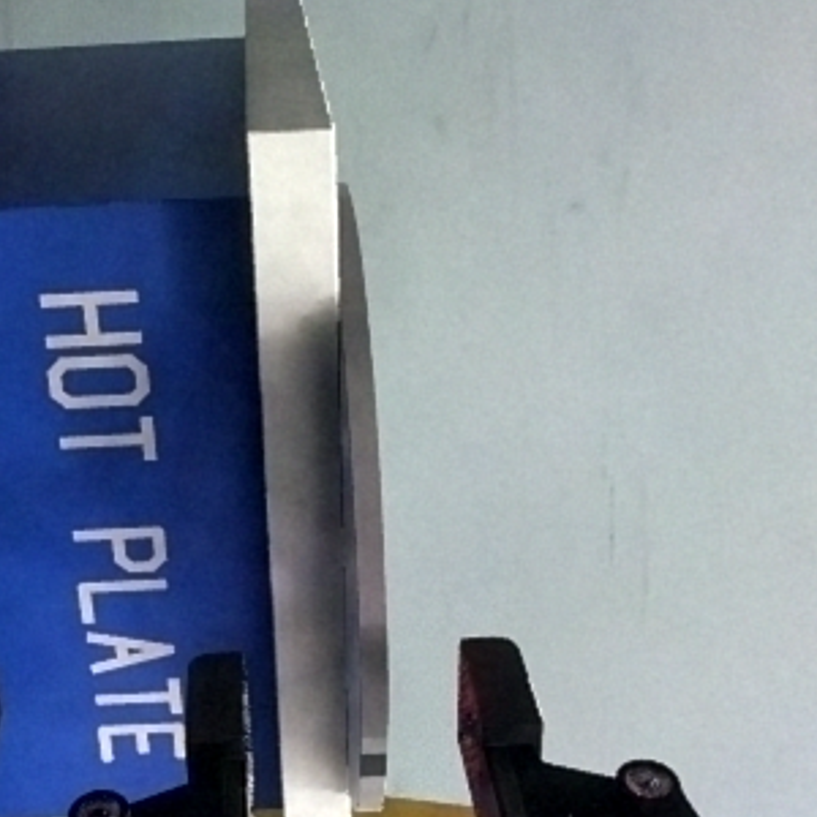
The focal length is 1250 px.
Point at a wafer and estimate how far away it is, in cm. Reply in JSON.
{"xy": [352, 396], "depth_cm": 17.3}
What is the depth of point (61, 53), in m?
0.291
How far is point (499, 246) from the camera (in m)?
0.672
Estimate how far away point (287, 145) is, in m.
0.171
